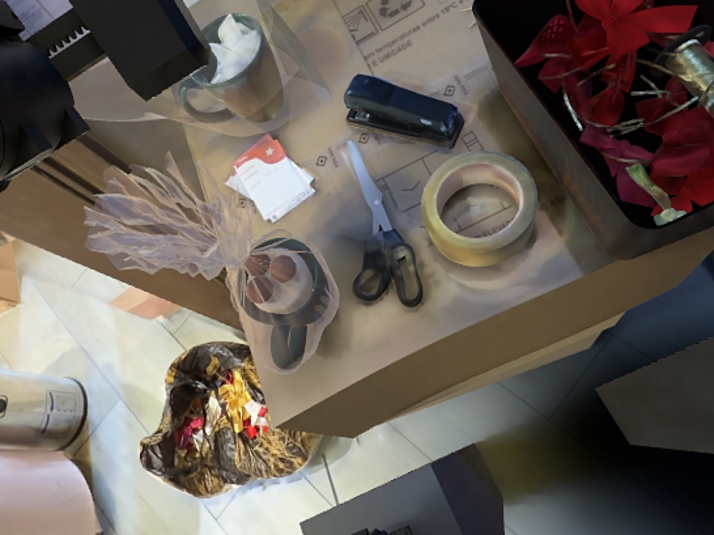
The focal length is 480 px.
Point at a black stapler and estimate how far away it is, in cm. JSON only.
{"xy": [390, 110], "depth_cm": 50.9}
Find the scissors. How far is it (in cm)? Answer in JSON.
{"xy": [379, 250], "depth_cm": 50.4}
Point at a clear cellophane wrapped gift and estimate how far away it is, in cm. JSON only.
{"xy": [187, 233], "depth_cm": 35.8}
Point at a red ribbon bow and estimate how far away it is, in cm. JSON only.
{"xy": [630, 28], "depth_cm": 42.6}
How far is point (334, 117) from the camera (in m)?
0.583
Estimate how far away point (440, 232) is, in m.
0.454
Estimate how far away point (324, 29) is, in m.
0.627
